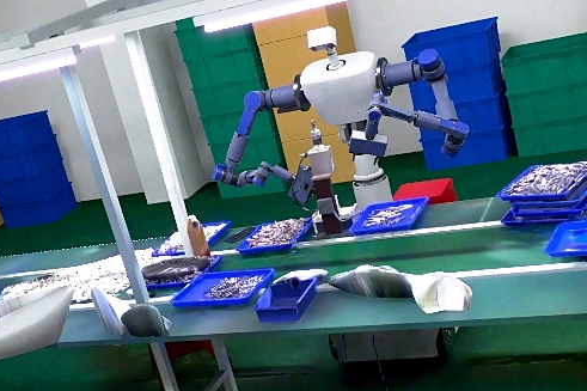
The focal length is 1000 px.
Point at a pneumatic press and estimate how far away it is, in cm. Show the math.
Location: (324, 196)
Endpoints: (291, 193), (333, 189)
Span in pixels = √((333 - 291)² + (193 - 189)²) = 42 px
True span ≈ 17.4 cm
Depth = focal length · true span / span in pixels = 1000 · 17.4 / 42 = 414.3 cm
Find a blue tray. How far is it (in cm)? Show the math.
Location: (408, 213)
Endpoints: (355, 221), (420, 212)
Span in pixels = √((420 - 355)² + (221 - 212)²) = 66 px
True span ≈ 26.9 cm
Depth = focal length · true span / span in pixels = 1000 · 26.9 / 66 = 407.6 cm
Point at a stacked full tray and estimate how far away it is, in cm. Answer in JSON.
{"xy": [507, 197], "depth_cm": 362.1}
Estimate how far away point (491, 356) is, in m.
4.439
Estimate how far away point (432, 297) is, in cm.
316.2
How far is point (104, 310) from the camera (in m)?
3.734
